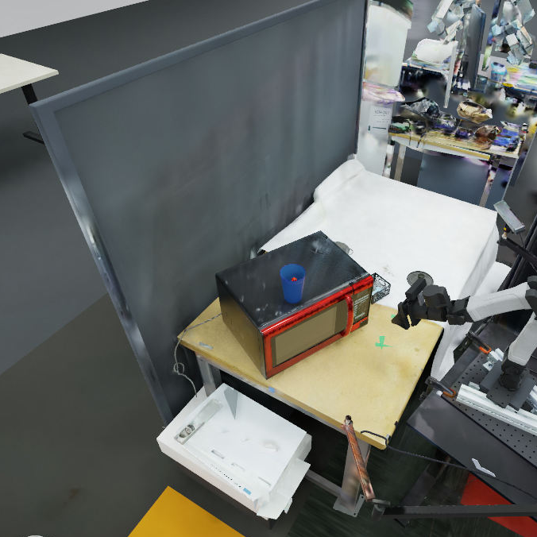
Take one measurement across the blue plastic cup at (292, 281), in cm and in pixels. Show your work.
Physical size ~ 13.6 cm
Edges: (292, 263), (292, 303)
Size in the image = 303 - 263 = 40 px
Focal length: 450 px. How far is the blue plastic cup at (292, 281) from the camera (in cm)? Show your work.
Distance = focal length * physical size / size in the image = 450 * 13.6 / 40 = 153.0 cm
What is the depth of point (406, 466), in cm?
220.0
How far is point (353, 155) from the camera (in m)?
2.824
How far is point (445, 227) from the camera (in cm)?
241.3
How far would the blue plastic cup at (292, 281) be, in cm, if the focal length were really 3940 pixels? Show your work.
Distance = focal length * physical size / size in the image = 3940 * 13.6 / 40 = 1339.6 cm
